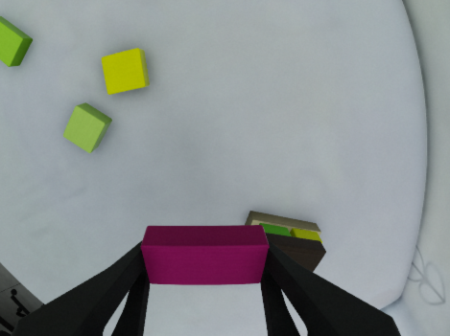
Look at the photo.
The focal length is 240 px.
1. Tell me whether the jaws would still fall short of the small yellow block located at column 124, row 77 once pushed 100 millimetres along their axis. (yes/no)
No
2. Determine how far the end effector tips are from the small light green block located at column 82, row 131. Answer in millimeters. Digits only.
124
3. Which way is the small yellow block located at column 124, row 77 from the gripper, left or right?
left
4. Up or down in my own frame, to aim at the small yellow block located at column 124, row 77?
up
